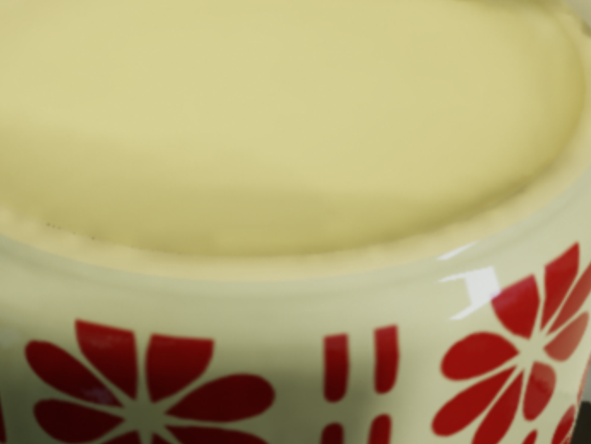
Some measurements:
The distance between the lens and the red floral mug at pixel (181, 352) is 8 cm.
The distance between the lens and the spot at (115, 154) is 10 cm.
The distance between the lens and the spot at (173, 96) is 11 cm.
